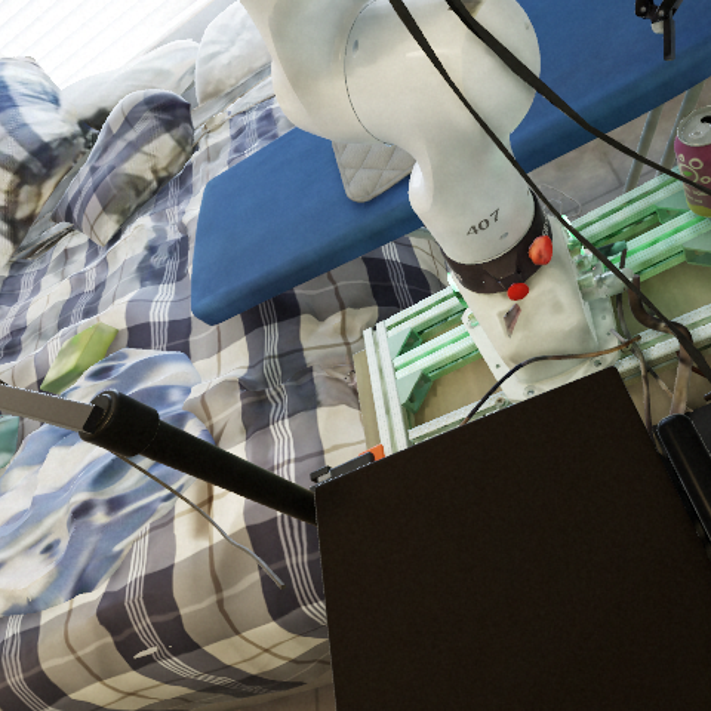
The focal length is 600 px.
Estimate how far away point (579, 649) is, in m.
0.405
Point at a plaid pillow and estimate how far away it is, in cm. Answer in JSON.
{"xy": [137, 128], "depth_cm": 174.0}
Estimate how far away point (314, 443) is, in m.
0.973
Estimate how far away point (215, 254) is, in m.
1.076
